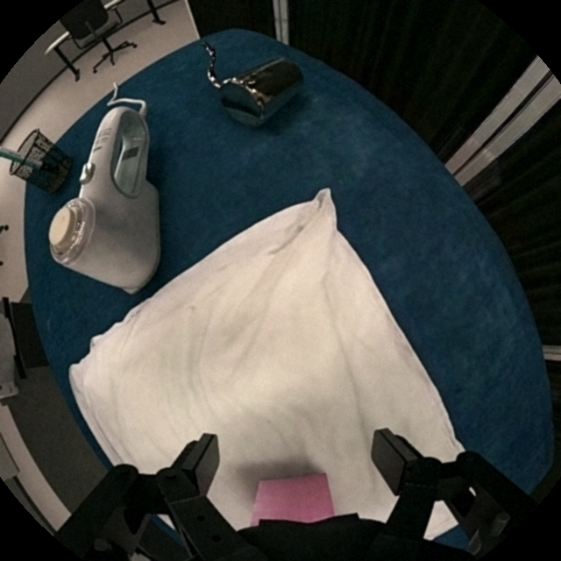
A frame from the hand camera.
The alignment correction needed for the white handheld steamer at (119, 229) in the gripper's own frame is 147 mm left and 142 mm up.
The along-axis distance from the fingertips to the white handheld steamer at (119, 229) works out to 39 mm.
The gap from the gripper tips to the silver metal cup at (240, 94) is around 307 mm.
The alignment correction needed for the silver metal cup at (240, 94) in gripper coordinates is 52 mm left and 299 mm up.
